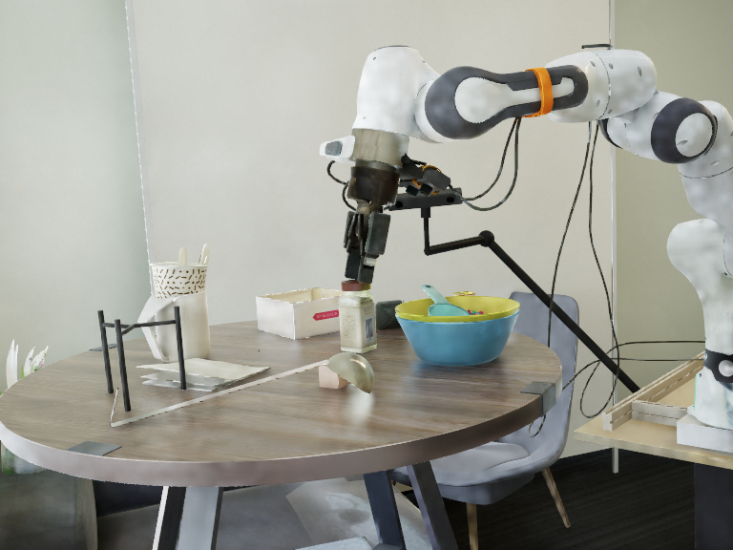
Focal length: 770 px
distance camera to the yellow bowl at (511,306):
110.7 centimeters
less depth (pixel (324,165) vs the glass spice jar at (356,339)):
the glass spice jar at (356,339)
camera-to-light wooden box at (299,306) distance:
127.6 centimeters
sensor-to-blue bowl at (478,347) distance:
102.9 centimeters
